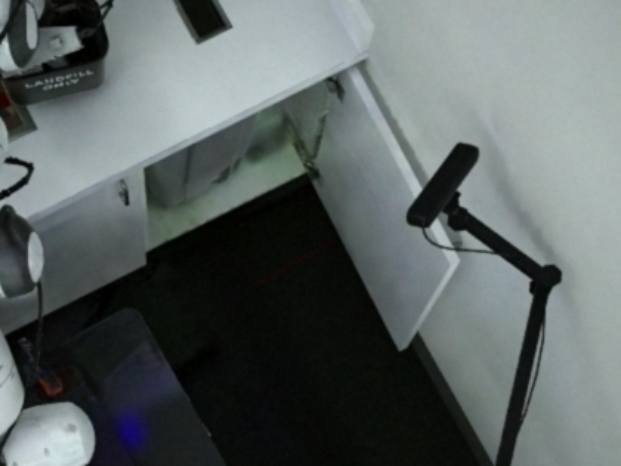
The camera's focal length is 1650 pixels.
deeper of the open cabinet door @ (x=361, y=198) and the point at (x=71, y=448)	The open cabinet door @ (x=361, y=198)
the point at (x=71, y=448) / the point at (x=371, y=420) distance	131 centimeters
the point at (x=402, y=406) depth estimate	355 centimeters
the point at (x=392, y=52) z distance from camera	274 centimeters
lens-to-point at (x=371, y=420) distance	354 centimeters
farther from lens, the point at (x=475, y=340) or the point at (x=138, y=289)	The point at (x=138, y=289)
